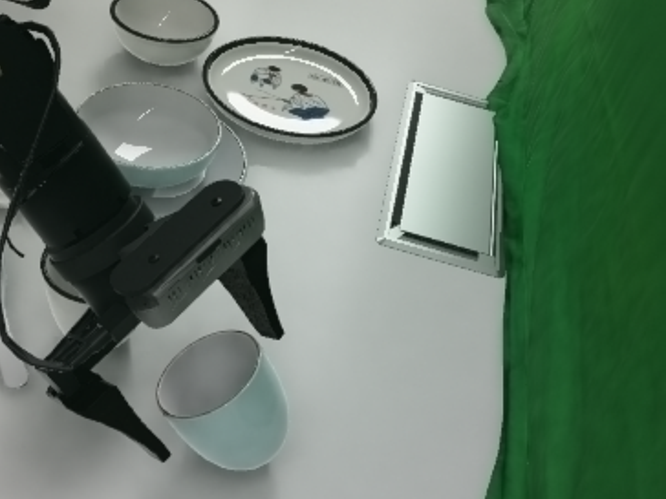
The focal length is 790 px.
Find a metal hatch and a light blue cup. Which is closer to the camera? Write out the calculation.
Metal hatch: pixel (440, 130), depth ≈ 85.9 cm
Light blue cup: pixel (198, 390), depth ≈ 53.0 cm
Comparison: 53.0 < 85.9
Closer: light blue cup
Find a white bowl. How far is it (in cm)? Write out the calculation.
Pixel: (161, 17)
Edges: (113, 27), (219, 27)
Span in pixels = 219 - 113 = 106 px
Physical span ≈ 10.9 cm
Depth = focal length · physical span / span in pixels = 790 · 10.9 / 106 = 81.2 cm
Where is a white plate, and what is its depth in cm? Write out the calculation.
Pixel: (315, 75)
Edges: (203, 68), (374, 111)
Span in pixels = √((374 - 203)² + (111 - 68)²) = 176 px
Physical span ≈ 18.4 cm
Depth = focal length · physical span / span in pixels = 790 · 18.4 / 176 = 82.6 cm
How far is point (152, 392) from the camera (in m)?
0.558
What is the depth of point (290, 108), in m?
0.823
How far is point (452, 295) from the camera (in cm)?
68.4
